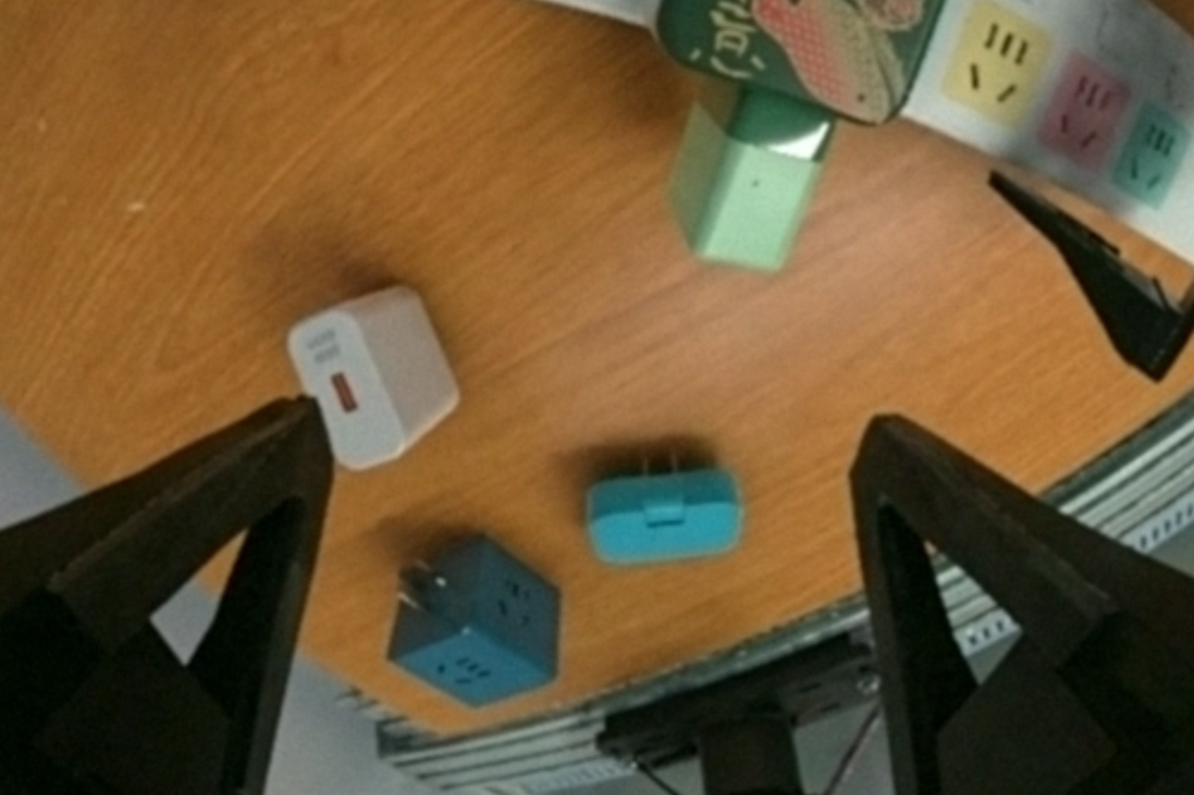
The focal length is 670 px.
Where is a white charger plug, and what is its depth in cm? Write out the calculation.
Position in the image: (390, 392)
Edges: (344, 303), (407, 448)
Span in pixels = sqrt((407 - 344)**2 + (448 - 303)**2) = 158 px
Real span ~ 4.9 cm
Depth = focal length * real span / span in pixels = 670 * 4.9 / 158 = 20.8 cm
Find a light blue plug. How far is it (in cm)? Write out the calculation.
Position in the image: (645, 509)
Edges: (587, 513), (739, 497)
Span in pixels = sqrt((739 - 587)**2 + (513 - 497)**2) = 153 px
Real span ~ 6.2 cm
Depth = focal length * real span / span in pixels = 670 * 6.2 / 153 = 27.2 cm
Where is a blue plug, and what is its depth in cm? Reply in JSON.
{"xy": [462, 602], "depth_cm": 27.9}
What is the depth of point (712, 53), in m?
0.122
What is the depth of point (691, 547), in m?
0.293
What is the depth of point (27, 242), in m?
0.234
